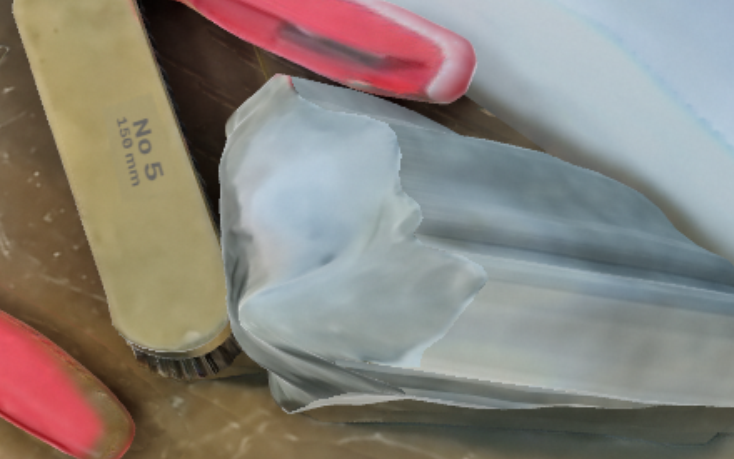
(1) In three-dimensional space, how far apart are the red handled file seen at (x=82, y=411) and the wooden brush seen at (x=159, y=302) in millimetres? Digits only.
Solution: 42
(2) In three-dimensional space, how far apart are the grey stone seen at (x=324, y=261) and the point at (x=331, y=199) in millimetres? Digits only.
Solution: 20
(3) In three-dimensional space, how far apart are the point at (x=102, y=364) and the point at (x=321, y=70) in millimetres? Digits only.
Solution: 122
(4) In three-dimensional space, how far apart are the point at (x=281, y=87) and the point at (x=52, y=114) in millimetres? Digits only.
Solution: 77
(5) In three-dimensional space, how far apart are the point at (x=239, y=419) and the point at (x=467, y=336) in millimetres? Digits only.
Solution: 115
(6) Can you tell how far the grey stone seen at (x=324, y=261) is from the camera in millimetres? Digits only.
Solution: 432
